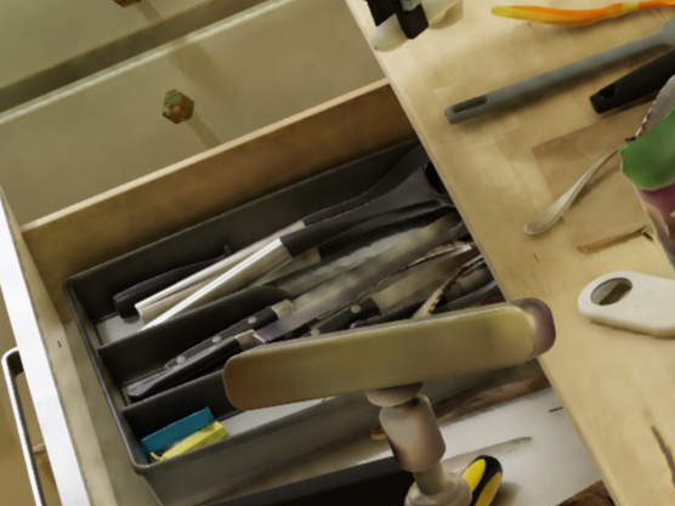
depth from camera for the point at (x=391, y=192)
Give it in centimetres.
291 centimeters
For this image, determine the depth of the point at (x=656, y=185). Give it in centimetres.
218 centimeters
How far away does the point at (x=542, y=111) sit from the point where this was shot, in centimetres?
266 centimeters
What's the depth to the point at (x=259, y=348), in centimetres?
186 centimeters
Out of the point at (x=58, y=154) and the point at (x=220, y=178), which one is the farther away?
the point at (x=58, y=154)
